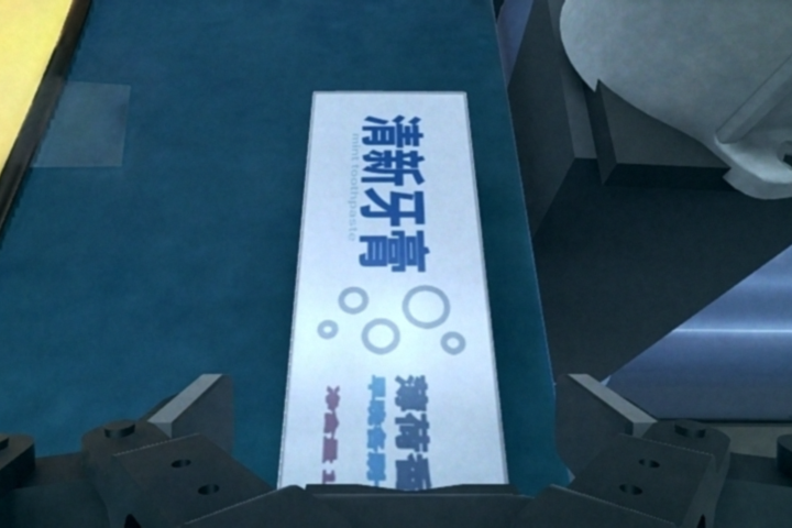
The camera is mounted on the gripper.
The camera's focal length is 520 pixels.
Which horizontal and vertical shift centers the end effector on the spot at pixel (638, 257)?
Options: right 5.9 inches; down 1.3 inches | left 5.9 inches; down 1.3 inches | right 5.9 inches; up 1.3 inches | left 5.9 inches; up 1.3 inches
right 5.9 inches; up 1.3 inches
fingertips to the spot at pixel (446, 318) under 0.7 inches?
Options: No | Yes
No
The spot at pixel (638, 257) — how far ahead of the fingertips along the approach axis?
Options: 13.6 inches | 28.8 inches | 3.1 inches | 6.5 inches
6.5 inches
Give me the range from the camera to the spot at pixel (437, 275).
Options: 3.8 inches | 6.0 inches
6.0 inches
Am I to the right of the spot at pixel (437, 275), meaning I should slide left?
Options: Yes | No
No
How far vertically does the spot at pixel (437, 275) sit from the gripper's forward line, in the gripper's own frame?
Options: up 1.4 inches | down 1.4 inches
up 1.4 inches
